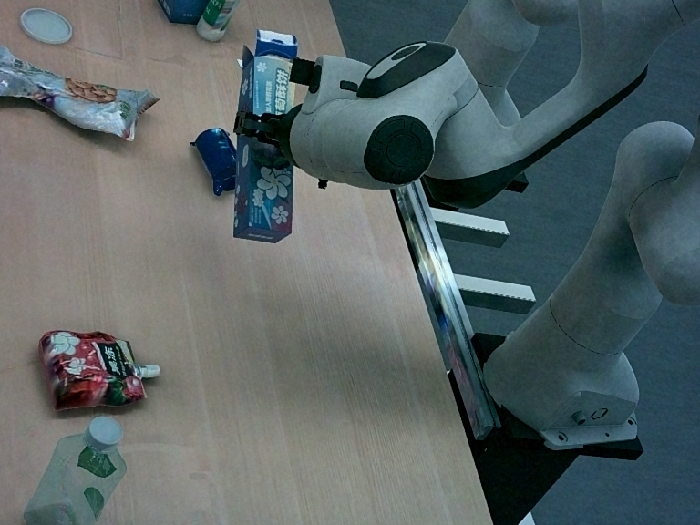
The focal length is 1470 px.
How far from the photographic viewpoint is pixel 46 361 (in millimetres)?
1550

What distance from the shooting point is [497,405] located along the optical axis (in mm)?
1847

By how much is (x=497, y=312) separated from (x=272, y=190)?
1566 mm

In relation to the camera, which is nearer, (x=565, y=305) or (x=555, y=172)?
(x=565, y=305)

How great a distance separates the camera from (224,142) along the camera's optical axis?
6.298 ft

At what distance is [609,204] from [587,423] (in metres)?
0.306

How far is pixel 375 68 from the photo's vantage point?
4.937ft

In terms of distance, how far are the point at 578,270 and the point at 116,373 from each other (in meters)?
0.562

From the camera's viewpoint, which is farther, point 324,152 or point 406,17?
point 406,17

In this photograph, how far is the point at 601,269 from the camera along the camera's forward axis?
5.662 ft

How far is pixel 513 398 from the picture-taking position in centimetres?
183.0

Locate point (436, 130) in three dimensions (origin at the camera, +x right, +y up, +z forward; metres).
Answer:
(0.085, 0.130, 1.451)

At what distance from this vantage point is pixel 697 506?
303.2 cm

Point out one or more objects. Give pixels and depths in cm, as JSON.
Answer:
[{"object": "blue pack", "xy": [207, 144], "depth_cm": 191.8}, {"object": "clear bottle", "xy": [80, 481], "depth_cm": 134.2}, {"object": "red jelly drink pouch", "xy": [84, 371], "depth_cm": 154.8}, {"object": "white round disc", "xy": [45, 32], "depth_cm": 198.5}, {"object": "silver snack bag", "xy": [71, 98], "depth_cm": 185.4}]

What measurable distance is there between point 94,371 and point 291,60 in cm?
46.6

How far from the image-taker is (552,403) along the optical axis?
5.929 ft

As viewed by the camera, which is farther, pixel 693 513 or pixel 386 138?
pixel 693 513

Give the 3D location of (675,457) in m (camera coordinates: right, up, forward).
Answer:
(0.691, -0.412, 3.114)
